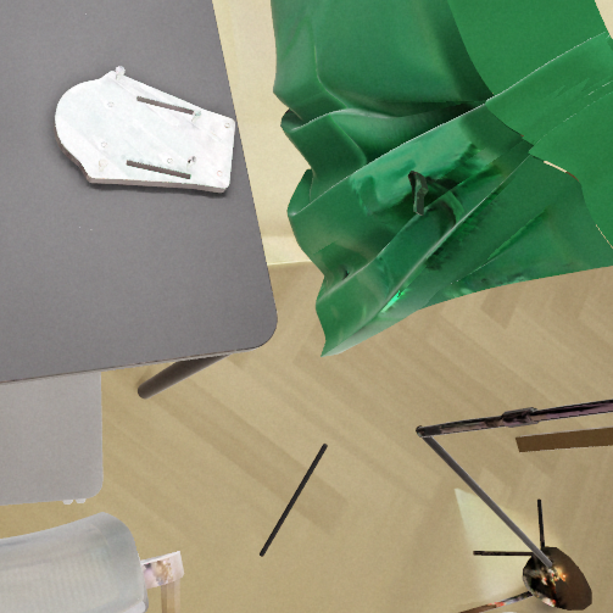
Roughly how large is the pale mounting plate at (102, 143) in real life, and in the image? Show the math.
True size ~ 28.0 cm
Edges: (53, 120), (233, 134)
Size in pixels = sqrt((233 - 53)**2 + (134 - 120)**2) = 181 px
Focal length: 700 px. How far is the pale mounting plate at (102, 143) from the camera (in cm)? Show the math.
Distance = focal length * true size / size in pixels = 700 * 28.0 / 181 = 108.3 cm
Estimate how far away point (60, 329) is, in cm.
94.6
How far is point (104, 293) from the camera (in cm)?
98.1
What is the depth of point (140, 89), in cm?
108.7
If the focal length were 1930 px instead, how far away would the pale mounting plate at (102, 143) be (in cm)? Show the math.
Distance = focal length * true size / size in pixels = 1930 * 28.0 / 181 = 298.6 cm
